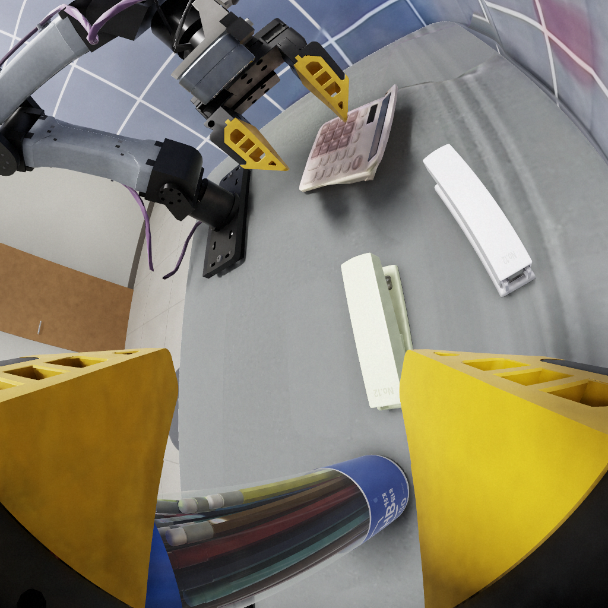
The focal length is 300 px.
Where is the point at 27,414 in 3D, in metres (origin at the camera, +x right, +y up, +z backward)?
(-0.034, -0.013, -0.024)

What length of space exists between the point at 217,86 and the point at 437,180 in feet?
0.537

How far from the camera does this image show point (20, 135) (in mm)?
210

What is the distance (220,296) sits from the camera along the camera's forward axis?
1.407 ft

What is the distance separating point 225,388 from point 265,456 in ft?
0.362

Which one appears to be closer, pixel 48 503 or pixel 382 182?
pixel 48 503

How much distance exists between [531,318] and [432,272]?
0.295 feet

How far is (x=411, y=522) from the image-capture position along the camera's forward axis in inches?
7.08

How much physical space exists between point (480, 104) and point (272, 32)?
0.221m

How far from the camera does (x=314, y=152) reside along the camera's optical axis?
36.1 centimetres

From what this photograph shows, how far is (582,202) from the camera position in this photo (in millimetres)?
153

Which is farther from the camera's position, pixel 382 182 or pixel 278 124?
pixel 278 124

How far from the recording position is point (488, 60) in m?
0.228

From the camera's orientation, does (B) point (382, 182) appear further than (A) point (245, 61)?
Yes

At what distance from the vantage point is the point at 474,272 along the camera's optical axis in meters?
0.208

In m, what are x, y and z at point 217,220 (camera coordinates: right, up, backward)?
(-0.130, 0.124, -0.425)

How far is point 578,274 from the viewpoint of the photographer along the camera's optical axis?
0.151 m
